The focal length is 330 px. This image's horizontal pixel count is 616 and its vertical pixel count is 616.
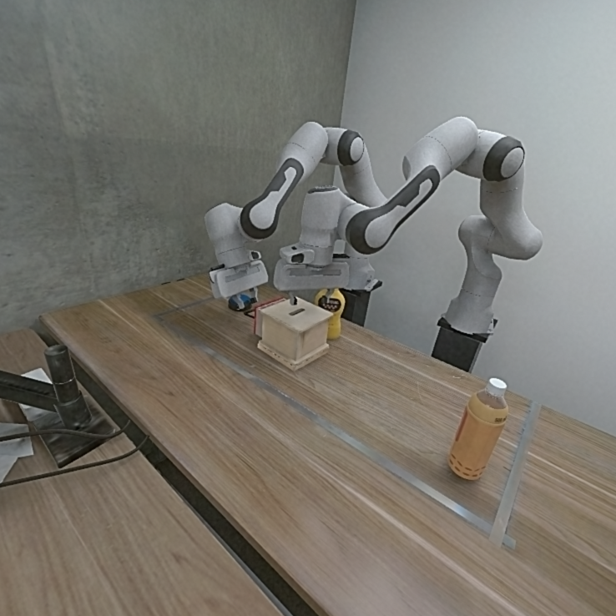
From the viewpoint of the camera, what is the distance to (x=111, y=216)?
1.096m

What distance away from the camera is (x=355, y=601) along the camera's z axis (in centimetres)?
44.6

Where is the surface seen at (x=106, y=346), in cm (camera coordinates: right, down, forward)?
(-55.3, 10.6, 89.9)

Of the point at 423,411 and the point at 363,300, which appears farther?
the point at 363,300

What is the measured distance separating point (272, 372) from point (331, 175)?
56.96 inches

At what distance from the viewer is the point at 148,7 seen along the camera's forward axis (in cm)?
98.4

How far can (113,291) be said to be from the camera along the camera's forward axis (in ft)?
3.887

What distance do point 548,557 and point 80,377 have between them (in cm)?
139.0

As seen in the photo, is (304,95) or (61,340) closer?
(61,340)

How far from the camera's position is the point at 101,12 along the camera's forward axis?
2.968ft

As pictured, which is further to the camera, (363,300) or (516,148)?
(363,300)

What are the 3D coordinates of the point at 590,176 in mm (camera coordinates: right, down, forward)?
(1091, -509, 1295)

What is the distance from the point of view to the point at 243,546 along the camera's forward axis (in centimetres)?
128.3

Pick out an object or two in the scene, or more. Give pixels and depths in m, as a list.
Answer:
- wooden box (300, 332): 0.847 m
- orange drink bottle (467, 451): 0.611 m

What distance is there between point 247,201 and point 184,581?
1.374m

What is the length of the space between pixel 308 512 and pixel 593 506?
536mm

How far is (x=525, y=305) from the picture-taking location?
1.552 m

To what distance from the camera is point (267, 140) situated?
1494 mm
